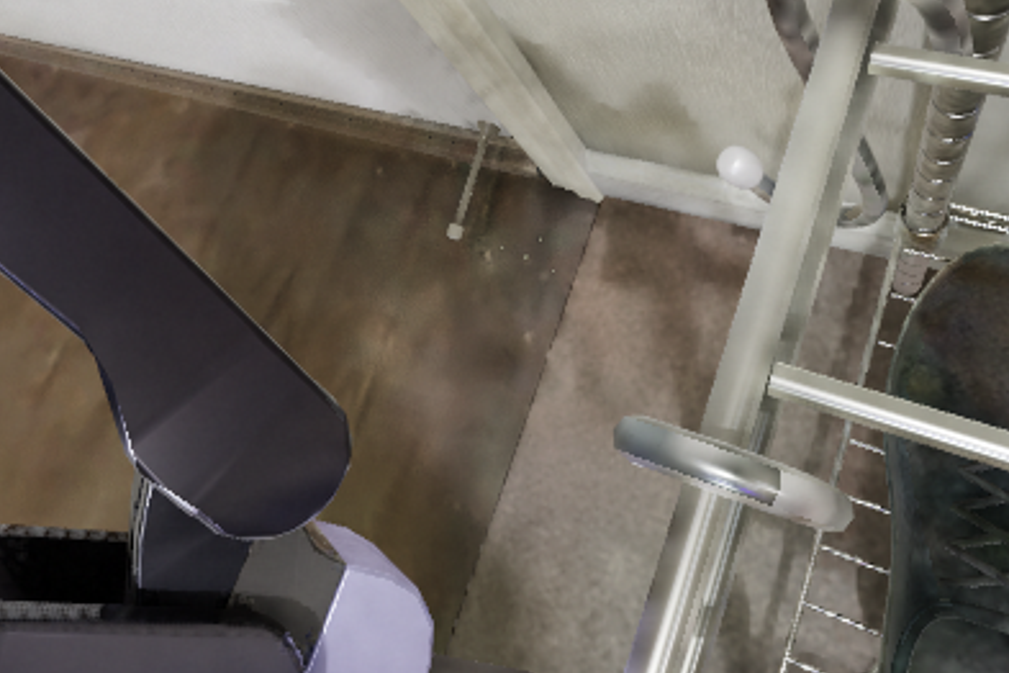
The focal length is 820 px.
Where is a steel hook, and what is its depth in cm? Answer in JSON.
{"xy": [738, 484], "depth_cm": 6.1}
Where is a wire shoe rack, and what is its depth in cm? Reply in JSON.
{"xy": [799, 235], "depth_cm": 7.1}
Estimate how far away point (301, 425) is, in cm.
6.5
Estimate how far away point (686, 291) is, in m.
0.679
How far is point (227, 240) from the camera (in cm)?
83.4
